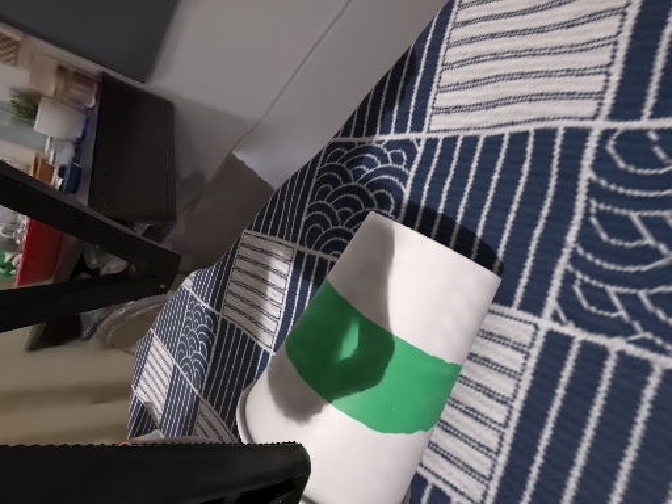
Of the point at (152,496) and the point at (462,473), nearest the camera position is the point at (152,496).
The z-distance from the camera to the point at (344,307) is 11.6 cm.
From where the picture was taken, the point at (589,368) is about 11.6 cm away.
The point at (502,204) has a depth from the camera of 14.6 cm.
